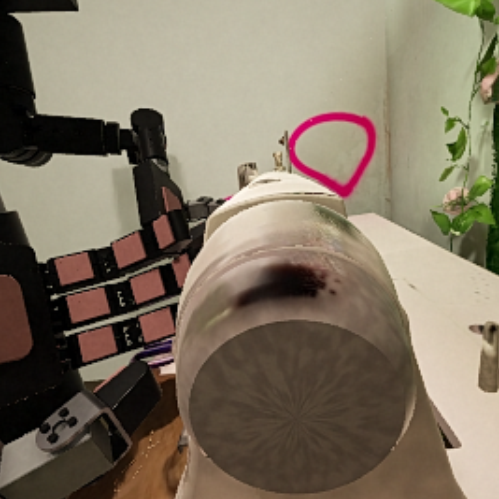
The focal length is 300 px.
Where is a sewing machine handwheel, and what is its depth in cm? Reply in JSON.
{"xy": [326, 402], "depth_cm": 8.3}
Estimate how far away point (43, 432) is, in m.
0.13
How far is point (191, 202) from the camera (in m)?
0.62
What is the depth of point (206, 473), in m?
0.15
